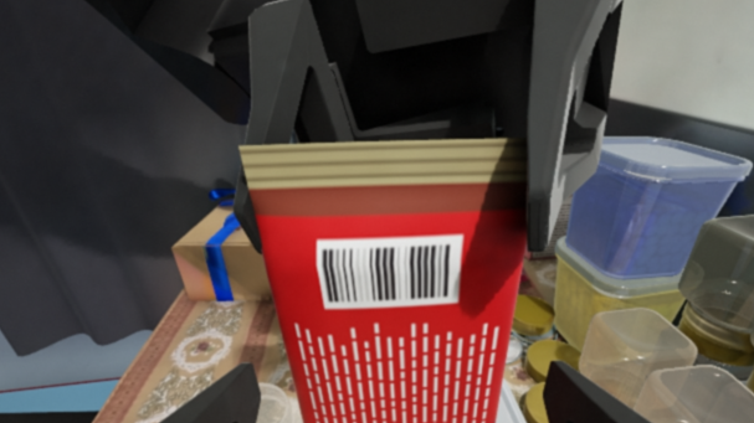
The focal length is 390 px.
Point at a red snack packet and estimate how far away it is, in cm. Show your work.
Pixel: (404, 294)
Endpoints: (276, 310), (515, 303)
Size in pixels = √((515 − 276)² + (310 − 303)²) = 239 px
Physical size ≈ 6.0 cm
Distance from the camera = focal length × physical size ÷ size in pixels = 390 × 6.0 ÷ 239 = 9.8 cm
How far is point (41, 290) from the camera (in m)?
0.967
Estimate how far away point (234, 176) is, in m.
0.871
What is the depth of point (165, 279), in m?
0.952
